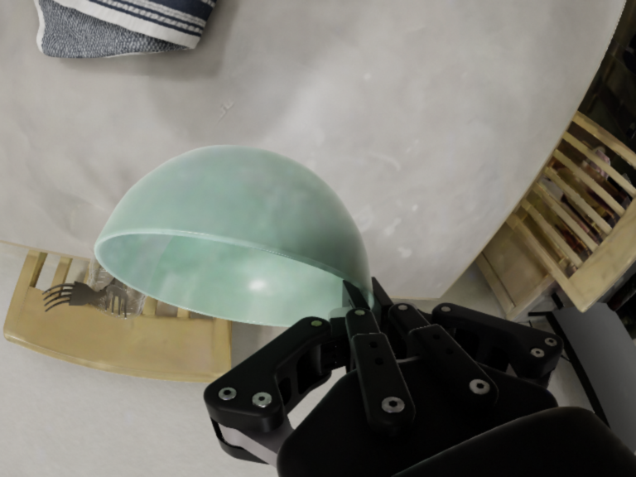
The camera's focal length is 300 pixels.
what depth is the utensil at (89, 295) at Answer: Close to 233 mm.
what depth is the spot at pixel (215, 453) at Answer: Close to 404 mm.
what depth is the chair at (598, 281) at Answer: Close to 544 mm.
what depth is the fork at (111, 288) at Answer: Close to 230 mm.
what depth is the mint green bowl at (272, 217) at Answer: Close to 98 mm.
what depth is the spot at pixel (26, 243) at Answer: Close to 335 mm.
